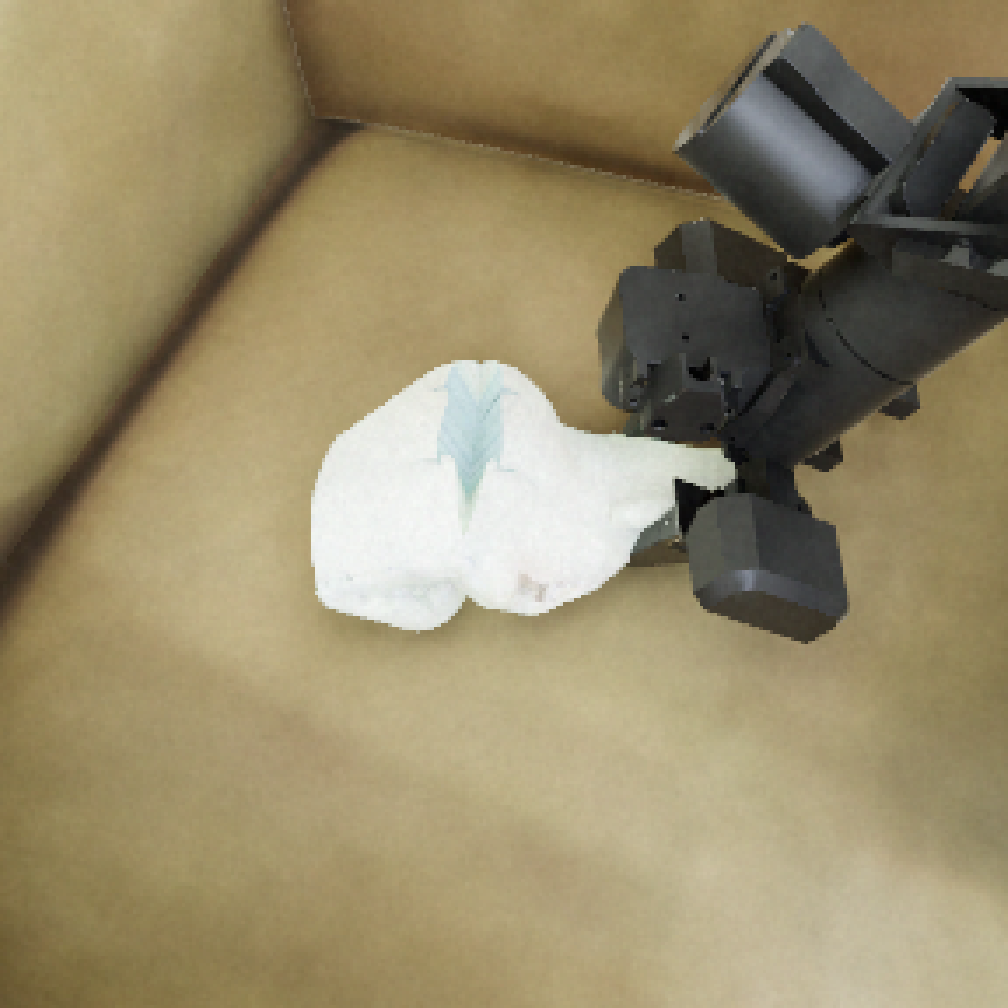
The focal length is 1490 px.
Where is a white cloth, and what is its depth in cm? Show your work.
Position in the image: (530, 533)
Edges: (501, 364), (536, 612)
Span in pixels = sqrt((536 - 501)**2 + (612 - 364)**2) = 250 px
Physical span ~ 10.8 cm
Distance from the camera = focal length * physical span / span in pixels = 1490 * 10.8 / 250 = 64.4 cm
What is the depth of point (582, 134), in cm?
83.1
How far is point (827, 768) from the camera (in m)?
0.602
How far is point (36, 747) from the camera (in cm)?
68.2
